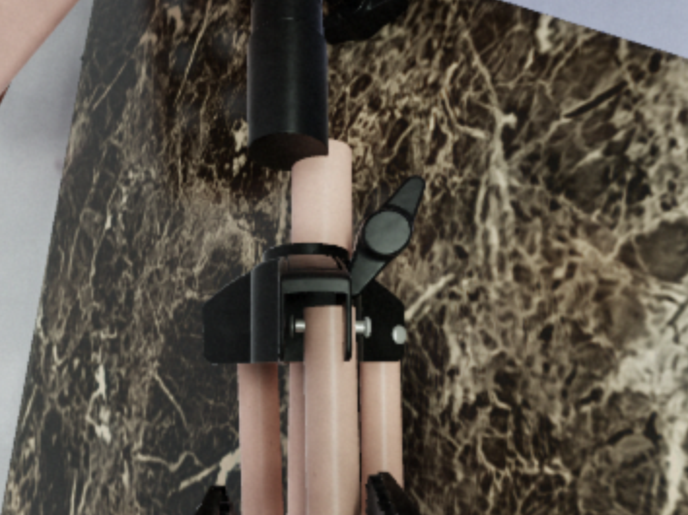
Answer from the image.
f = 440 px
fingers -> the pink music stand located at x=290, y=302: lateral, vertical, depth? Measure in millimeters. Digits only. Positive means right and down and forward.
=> (-2, -30, +35)
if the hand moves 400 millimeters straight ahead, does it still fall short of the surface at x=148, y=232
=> No.
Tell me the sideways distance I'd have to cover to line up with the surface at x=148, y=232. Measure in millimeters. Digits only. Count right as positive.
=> -82
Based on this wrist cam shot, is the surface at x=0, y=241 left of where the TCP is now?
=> Yes.
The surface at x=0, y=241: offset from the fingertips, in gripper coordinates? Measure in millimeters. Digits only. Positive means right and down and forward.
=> (-212, +37, +238)
